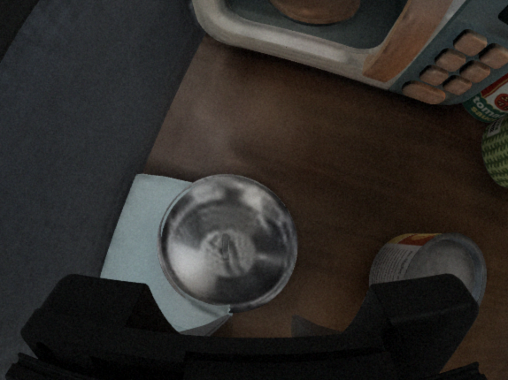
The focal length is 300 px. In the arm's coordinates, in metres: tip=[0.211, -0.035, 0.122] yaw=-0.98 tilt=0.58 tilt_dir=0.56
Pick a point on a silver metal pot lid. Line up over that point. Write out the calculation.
Silver metal pot lid: pixel (251, 229)
Going straight down, the gripper lands at: (260, 301)
Offset right in the image ≈ -0.006 m
Offset up in the image ≈ 0.050 m
Image right, in the arm's axes = (cos(yaw), sin(yaw)) = (cos(-0.98), sin(-0.98)) = (0.557, -0.830)
Image up, in the arm's axes = (-sin(yaw), cos(yaw)) = (0.830, 0.557)
Move = offset right × image right + offset up × image up = -0.006 × (0.557, -0.830) + 0.050 × (0.830, 0.557) = (0.038, 0.033) m
New position = tip + move = (0.211, -0.035) + (0.038, 0.033) = (0.249, -0.002) m
Length of the move = √(0.038² + 0.033²) = 0.050 m
Lined up before the move (within 0.02 m)? 0.050 ≥ 0.02, so no
